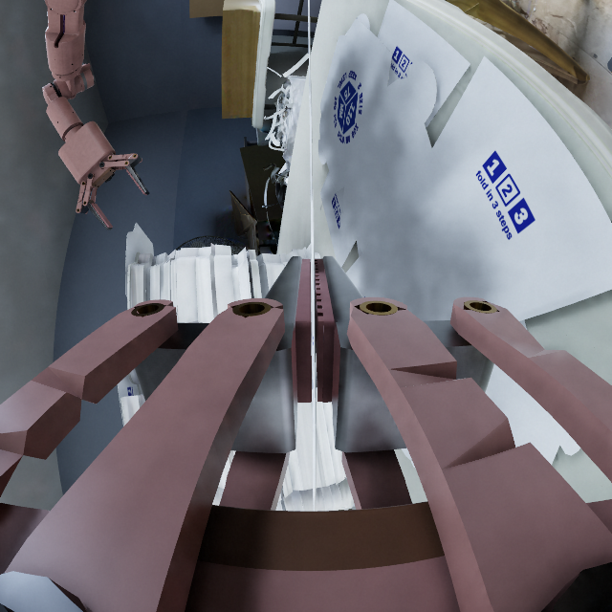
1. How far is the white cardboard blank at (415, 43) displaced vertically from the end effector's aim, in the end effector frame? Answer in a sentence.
Jog 14.3 cm up.
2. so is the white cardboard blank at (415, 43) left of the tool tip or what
no
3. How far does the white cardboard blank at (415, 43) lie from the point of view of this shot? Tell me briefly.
Roughly 13.5 cm from the viewpoint.
